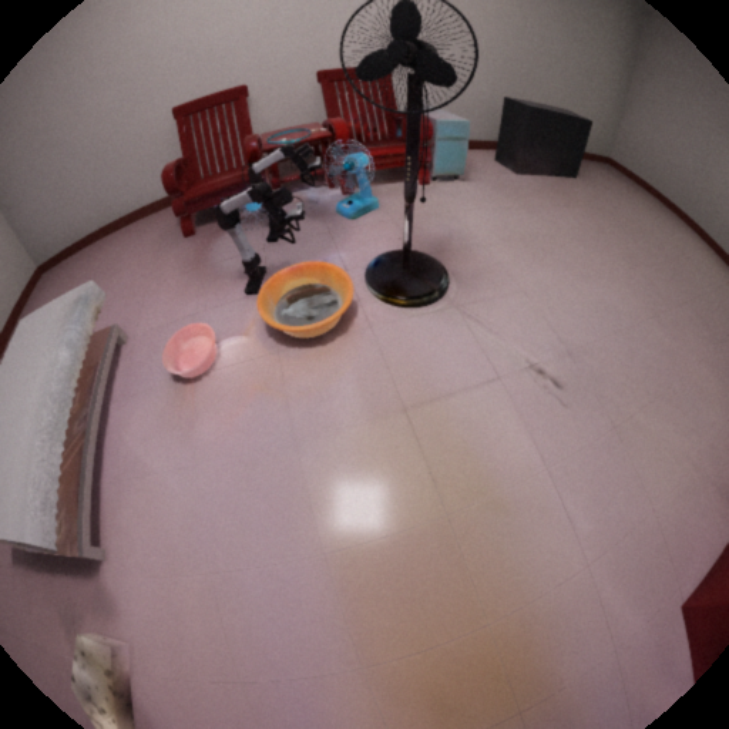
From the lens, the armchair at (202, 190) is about 1.7 m away.
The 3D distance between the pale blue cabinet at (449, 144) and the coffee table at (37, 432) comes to 2.8 m.
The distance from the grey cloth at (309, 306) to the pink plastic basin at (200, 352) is 0.5 m.
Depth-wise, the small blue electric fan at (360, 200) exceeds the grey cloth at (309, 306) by 0.5 m.
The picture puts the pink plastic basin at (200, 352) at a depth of 1.3 m.
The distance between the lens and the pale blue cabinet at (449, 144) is 1.9 m.
